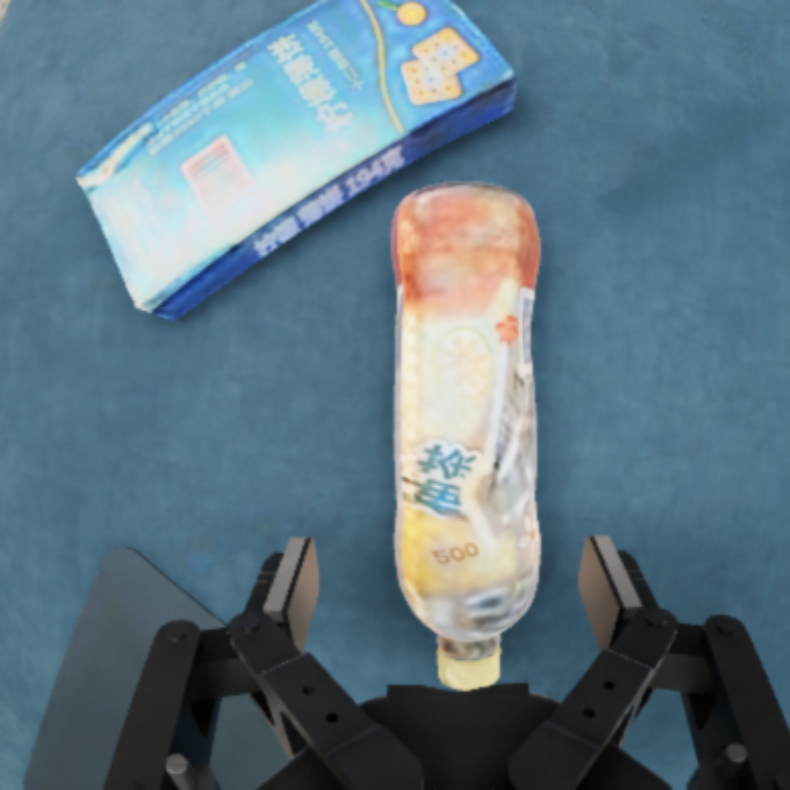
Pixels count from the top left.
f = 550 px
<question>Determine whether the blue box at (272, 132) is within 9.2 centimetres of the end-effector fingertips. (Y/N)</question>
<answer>N</answer>
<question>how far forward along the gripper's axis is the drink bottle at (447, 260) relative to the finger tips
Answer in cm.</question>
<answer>approximately 6.5 centimetres</answer>
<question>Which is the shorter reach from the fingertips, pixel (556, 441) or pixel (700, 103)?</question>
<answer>pixel (556, 441)</answer>
